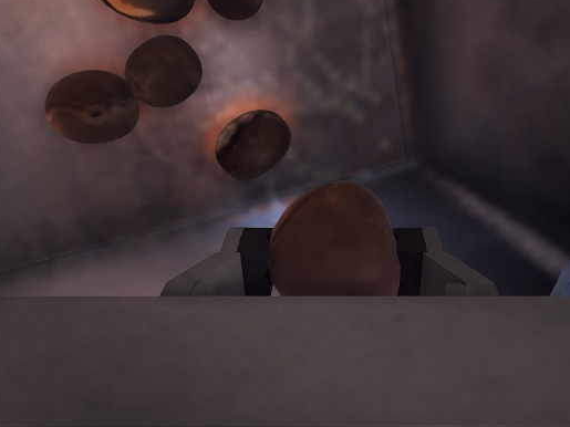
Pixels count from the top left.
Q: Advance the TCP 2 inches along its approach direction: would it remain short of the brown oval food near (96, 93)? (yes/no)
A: Yes
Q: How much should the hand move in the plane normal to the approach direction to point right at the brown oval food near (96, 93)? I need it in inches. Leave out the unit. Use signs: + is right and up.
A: (-5.3, 0.5)
